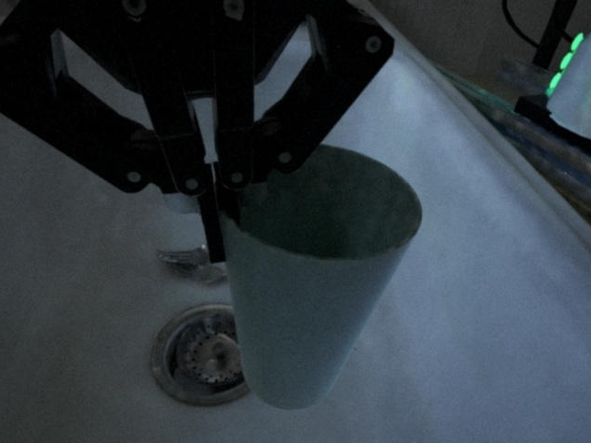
So how far away from us is the fork @ (211, 272) in this picture?
Roughly 49.2 centimeters from the viewpoint.
Please report the distance between the lens and the point at (291, 323).
It's 17.9 centimeters away.
Which is the more distant of the point at (378, 279) and the point at (75, 55)?
I think the point at (75, 55).
What's the camera's distance to the point at (452, 161)?
Looks like 34.8 centimeters.
Could you work out the distance between the fork @ (211, 272) and the point at (545, 264)?
Best guess: 34.6 centimeters.
Tell me the distance between the point at (75, 55) and the point at (138, 181).
About 42.9 centimeters apart.
